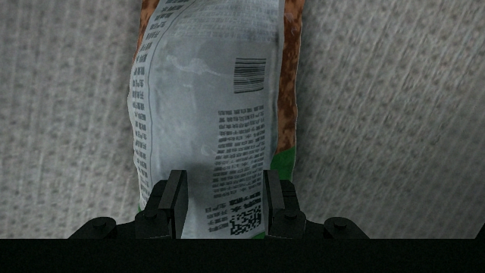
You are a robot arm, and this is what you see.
> Should the end effector go left or right so it's aligned with point (139, 49)?
left
> Is the gripper going to be short of point (218, 35) even after moving 10 mm in the direction it points? (yes/no)
yes
> How would you describe where point (235, 67) is, relative to the fingers, on all three gripper axes in mm? Count right and down and forward as positive.
(5, -56, 19)
